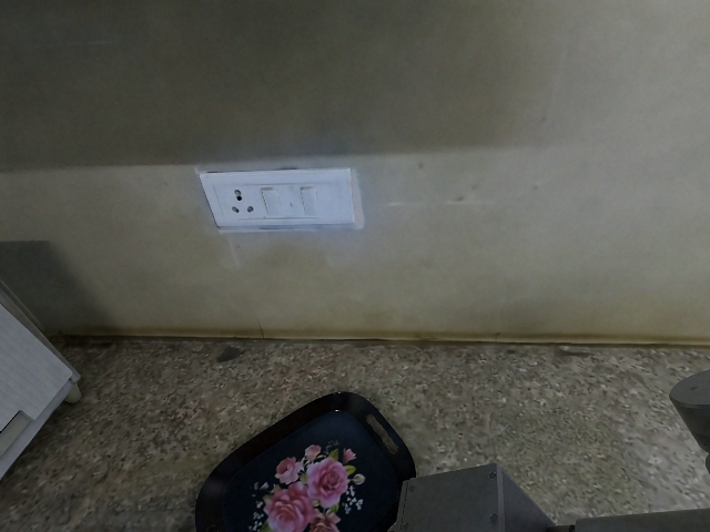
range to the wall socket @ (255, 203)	522 millimeters
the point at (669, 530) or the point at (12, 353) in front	the point at (669, 530)
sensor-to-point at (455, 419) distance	563 millimeters
